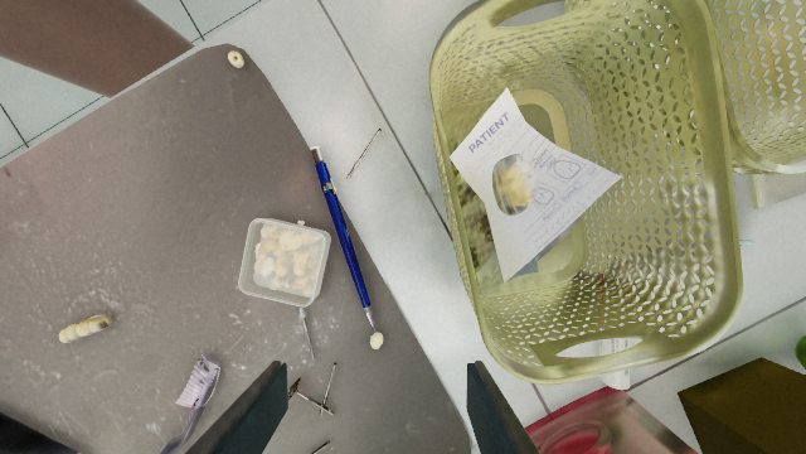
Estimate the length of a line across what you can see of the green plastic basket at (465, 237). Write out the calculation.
Physical span ≈ 17.7 cm
Edge pixels: (567, 12), (607, 374)
Span in the image = √((607 - 567)² + (374 - 12)²) = 364 px
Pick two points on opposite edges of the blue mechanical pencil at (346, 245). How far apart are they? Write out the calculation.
Physical span ≈ 13.0 cm
Edge pixels: (319, 162), (373, 326)
Span in the image = √((373 - 319)² + (326 - 162)²) = 173 px
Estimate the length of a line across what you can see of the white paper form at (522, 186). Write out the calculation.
Physical span ≈ 9.5 cm
Edge pixels: (471, 131), (564, 230)
Span in the image = √((564 - 471)² + (230 - 131)²) = 136 px
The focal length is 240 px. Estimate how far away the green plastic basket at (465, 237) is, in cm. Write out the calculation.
Depth = focal length × physical span / span in the image = 240 × 17.7 / 364 = 11.7 cm
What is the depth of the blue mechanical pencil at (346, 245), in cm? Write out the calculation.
Depth = focal length × physical span / span in the image = 240 × 13.0 / 173 = 18.0 cm
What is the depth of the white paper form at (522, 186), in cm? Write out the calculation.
Depth = focal length × physical span / span in the image = 240 × 9.5 / 136 = 16.8 cm
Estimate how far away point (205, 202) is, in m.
0.190
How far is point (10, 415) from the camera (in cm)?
20.3
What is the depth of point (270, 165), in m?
0.188
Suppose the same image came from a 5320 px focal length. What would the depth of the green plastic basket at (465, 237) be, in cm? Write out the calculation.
Depth = focal length × physical span / span in the image = 5320 × 17.7 / 364 = 258.7 cm
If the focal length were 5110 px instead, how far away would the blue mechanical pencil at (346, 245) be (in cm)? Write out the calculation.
Depth = focal length × physical span / span in the image = 5110 × 13.0 / 173 = 384.0 cm
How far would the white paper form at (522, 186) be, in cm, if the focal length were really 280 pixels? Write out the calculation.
Depth = focal length × physical span / span in the image = 280 × 9.5 / 136 = 19.6 cm
